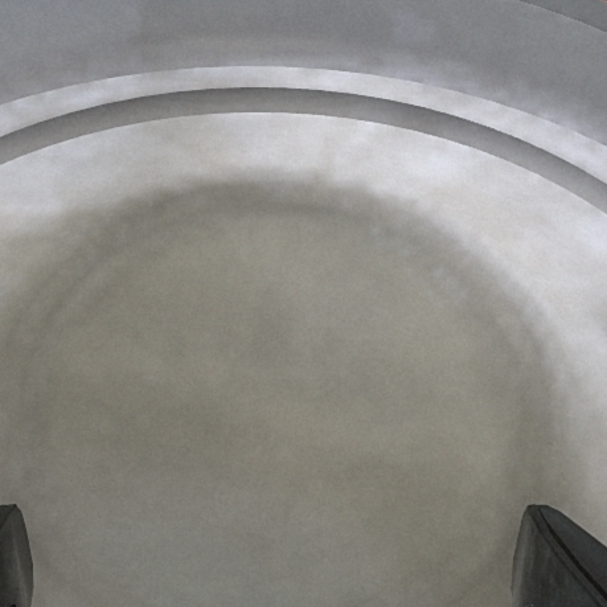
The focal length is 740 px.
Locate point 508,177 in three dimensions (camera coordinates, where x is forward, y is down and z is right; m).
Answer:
(0.076, -0.013, 0.021)

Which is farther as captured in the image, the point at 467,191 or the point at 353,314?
the point at 353,314

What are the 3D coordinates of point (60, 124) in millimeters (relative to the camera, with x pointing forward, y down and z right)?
(68, -16, -22)

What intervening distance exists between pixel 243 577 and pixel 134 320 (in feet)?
0.185

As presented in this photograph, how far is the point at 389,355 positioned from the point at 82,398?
5.3 centimetres

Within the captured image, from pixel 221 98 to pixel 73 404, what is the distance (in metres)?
0.077

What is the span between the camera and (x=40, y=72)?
5.6 cm

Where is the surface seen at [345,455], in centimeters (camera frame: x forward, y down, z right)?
(13.2, 2.7, 0.8)

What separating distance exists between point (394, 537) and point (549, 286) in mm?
60

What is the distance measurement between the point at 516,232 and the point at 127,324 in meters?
0.064

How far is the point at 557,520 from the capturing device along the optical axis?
92 mm

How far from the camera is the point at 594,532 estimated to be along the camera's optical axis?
122mm

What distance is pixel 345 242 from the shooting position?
4.63 inches

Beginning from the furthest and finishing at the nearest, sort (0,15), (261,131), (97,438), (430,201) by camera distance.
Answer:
(97,438)
(430,201)
(261,131)
(0,15)

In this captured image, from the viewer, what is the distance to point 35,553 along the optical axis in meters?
0.135

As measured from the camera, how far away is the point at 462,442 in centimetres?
13.2

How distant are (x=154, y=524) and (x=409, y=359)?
0.057 m

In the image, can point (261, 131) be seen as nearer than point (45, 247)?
Yes

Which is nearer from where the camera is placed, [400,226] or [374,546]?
[400,226]

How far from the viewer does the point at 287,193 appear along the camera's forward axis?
0.112m

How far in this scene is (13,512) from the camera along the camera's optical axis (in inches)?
3.63

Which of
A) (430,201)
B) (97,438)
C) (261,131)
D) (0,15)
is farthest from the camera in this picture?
(97,438)

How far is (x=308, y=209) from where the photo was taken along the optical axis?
11.5 cm
